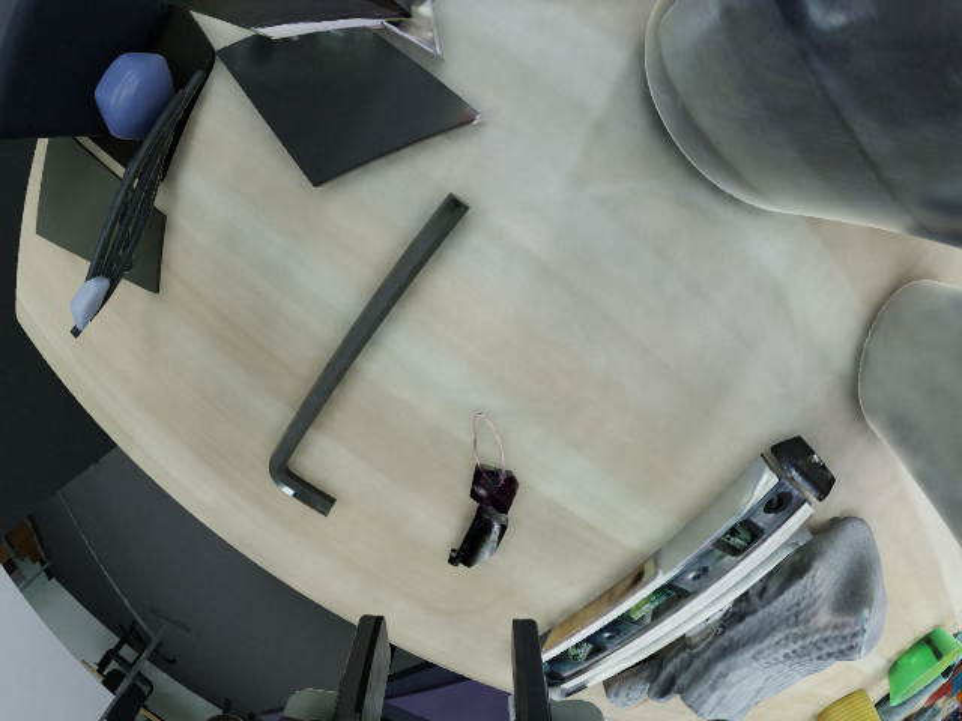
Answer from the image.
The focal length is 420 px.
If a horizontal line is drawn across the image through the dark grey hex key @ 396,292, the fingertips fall below it.
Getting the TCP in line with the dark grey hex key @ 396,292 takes 2.1 centimetres left and 9.2 centimetres up.
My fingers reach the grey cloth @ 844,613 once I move 19.3 centimetres right, 5.3 centimetres down and 1.5 centimetres forward.
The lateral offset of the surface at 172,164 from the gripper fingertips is 13.3 centimetres left.
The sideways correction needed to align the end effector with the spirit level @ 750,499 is 12.5 centimetres right.
